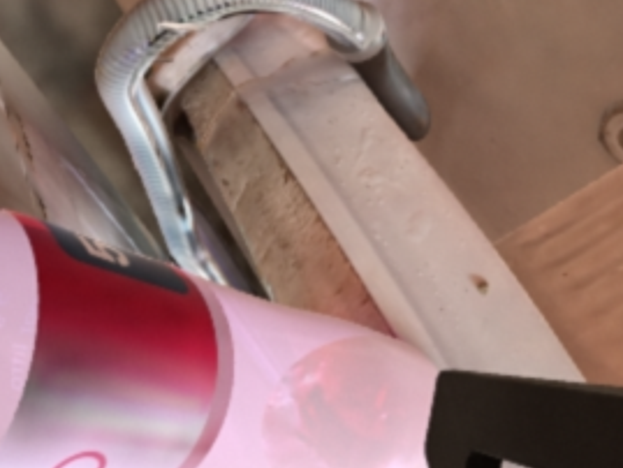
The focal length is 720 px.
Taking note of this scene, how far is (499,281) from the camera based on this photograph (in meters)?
0.30

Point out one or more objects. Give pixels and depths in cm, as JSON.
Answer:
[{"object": "grey ribbed drain hose", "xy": [353, 22], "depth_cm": 35.9}]

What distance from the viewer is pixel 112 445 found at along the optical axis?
139mm

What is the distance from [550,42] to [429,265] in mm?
416

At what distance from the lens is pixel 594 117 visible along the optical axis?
621mm

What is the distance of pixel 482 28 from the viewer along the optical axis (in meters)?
0.62

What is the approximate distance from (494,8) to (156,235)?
0.48 metres

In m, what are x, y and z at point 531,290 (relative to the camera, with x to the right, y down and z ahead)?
(0.125, 0.029, 0.394)

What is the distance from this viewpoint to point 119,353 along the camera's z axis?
13.7 cm

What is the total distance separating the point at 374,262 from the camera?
0.31 m

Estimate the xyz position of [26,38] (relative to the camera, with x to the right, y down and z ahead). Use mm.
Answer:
(-248, -182, 595)

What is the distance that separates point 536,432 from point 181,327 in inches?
3.73

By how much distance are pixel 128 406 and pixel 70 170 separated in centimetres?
37.2

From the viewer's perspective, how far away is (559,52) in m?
0.64

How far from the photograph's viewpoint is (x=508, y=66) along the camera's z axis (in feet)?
2.06
